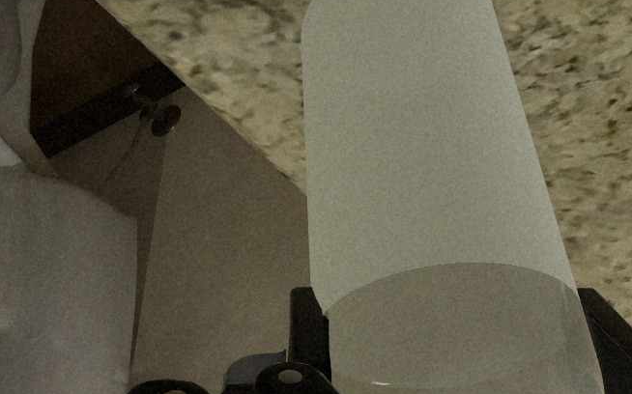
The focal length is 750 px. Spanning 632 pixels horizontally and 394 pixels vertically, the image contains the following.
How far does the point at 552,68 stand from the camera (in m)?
0.286

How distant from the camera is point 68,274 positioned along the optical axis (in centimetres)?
86.0

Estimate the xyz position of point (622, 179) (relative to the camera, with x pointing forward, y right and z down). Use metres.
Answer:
(0.339, 0.139, -0.008)

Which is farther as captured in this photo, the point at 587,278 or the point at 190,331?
the point at 190,331

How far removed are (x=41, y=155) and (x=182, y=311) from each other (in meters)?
0.315

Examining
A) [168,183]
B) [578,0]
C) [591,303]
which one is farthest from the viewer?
[168,183]

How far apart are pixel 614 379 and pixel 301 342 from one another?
0.059 metres

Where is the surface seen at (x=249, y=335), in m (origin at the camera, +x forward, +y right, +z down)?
(0.882, -0.078, 0.164)

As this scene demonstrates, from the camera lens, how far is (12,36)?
1077 mm

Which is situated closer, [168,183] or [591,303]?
[591,303]

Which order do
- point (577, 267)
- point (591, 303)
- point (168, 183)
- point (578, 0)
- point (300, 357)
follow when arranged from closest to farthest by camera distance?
point (300, 357), point (591, 303), point (578, 0), point (577, 267), point (168, 183)

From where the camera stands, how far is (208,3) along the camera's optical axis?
0.851 feet

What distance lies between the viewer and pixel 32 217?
2.935 ft

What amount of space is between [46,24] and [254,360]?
1.282 m

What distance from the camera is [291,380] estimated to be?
0.120 m

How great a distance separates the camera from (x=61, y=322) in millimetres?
817

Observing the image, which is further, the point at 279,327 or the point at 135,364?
the point at 135,364

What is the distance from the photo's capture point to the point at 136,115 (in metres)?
1.316

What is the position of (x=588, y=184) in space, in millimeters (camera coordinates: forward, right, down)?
(342, 125, -6)

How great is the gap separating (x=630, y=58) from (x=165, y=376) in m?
0.761

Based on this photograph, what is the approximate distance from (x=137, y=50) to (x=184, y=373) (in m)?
0.663

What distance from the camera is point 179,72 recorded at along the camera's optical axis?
0.286 metres

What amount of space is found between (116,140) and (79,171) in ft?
0.292
